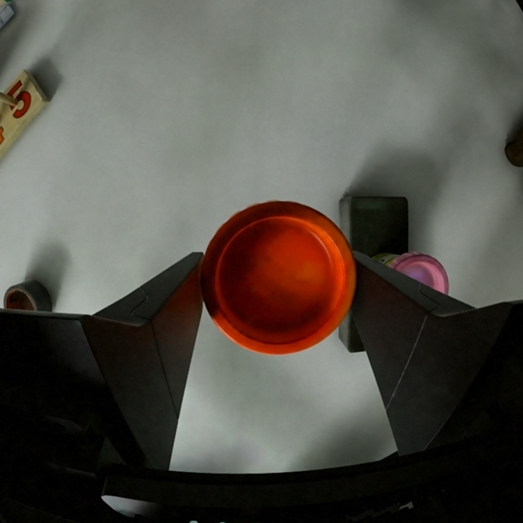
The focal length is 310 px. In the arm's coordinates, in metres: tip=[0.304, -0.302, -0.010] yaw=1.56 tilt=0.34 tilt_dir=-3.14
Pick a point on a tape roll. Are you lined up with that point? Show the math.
Tape roll: at (35, 296)
Spot straight below the gripper: (270, 261)
Offset right in the picture ~ -0.201 m
Offset up in the picture ~ -0.048 m
Picture right, in the arm's axes = (cos(yaw), sin(yaw)) = (cos(1.56), sin(1.56)) = (0.011, 1.000)
Picture up, in the arm's axes = (-sin(yaw), cos(yaw)) = (-1.000, 0.011)
Move = offset right * picture right + offset up * picture up = -0.201 * (0.011, 1.000) + (-0.048) * (-1.000, 0.011) = (0.046, -0.202) m
Target = tip + move = (0.304, -0.302) + (0.046, -0.202) = (0.350, -0.504) m
Length of the move = sqrt(0.046**2 + (-0.202)**2) = 0.207 m
Lined up (within 0.02 m)? 0.207 >= 0.02, so no
